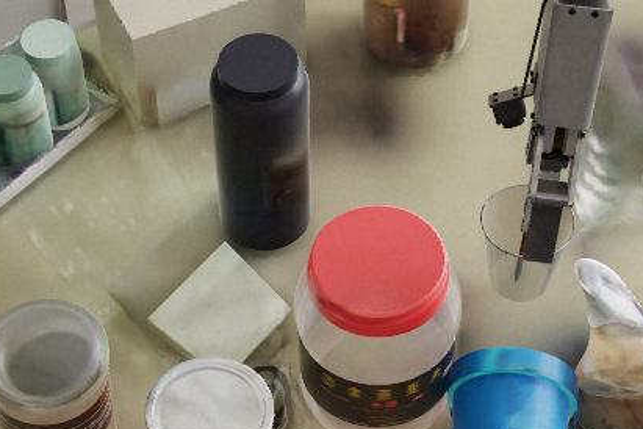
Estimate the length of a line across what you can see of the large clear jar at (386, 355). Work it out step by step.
Physical span: about 13.7 cm
Opposite edges: (298, 355), (454, 355)
Span in the image = 454 - 298 = 156 px
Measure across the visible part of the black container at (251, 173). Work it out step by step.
Physical span: about 9.0 cm
Opposite edges: (212, 142), (309, 141)
Span in the image = sqrt((309 - 212)^2 + (142 - 141)^2) = 97 px
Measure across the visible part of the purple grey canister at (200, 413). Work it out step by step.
Physical span: about 10.5 cm
Opposite edges: (144, 413), (273, 413)
Span in the image = 273 - 144 = 129 px
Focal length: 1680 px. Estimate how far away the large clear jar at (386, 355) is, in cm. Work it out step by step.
Depth = focal length * physical span / span in the image = 1680 * 13.7 / 156 = 147.5 cm
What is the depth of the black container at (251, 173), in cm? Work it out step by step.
Depth = focal length * physical span / span in the image = 1680 * 9.0 / 97 = 155.9 cm
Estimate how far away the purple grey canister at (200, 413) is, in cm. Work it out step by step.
Depth = focal length * physical span / span in the image = 1680 * 10.5 / 129 = 136.7 cm
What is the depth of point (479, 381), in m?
1.457
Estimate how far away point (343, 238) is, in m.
1.416
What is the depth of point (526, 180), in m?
1.707
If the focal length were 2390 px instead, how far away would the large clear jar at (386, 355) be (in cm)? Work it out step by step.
Depth = focal length * physical span / span in the image = 2390 * 13.7 / 156 = 209.9 cm
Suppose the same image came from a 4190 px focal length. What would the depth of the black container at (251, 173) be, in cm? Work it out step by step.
Depth = focal length * physical span / span in the image = 4190 * 9.0 / 97 = 388.8 cm
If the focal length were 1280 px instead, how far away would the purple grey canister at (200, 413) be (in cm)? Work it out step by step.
Depth = focal length * physical span / span in the image = 1280 * 10.5 / 129 = 104.2 cm
